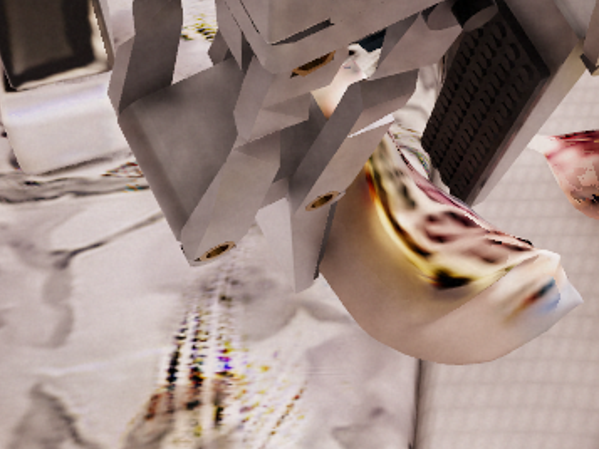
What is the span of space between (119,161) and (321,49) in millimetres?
300

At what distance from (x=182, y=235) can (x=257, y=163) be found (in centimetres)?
2.6

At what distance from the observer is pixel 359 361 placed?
0.310 metres

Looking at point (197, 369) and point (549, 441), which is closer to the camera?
point (549, 441)

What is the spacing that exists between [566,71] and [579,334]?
150mm

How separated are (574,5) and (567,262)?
177 mm

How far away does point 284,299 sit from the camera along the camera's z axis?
33.0 cm

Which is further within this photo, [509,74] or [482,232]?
[482,232]

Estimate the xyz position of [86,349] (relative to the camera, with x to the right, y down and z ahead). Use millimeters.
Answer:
(-69, 40, 322)

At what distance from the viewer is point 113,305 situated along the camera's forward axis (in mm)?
334

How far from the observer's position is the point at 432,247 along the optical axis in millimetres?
203

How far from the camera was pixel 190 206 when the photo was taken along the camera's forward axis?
0.501 ft

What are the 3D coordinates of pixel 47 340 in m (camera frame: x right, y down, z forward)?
(-0.083, 0.038, 0.327)

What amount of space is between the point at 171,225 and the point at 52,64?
22.4 cm

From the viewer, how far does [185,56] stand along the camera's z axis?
0.426 metres

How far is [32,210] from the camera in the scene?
36.9 cm

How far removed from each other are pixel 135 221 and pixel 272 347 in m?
0.079

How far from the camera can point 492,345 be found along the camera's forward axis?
22.4cm

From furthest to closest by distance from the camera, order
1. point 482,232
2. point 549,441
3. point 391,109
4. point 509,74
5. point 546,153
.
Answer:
point 546,153
point 549,441
point 482,232
point 509,74
point 391,109

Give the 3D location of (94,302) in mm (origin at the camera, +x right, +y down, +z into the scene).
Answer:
(-69, 26, 334)

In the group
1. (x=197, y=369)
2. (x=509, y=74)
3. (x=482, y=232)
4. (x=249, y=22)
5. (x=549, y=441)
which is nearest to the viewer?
(x=249, y=22)

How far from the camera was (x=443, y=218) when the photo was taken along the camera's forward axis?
8.42 inches

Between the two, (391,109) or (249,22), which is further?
(391,109)
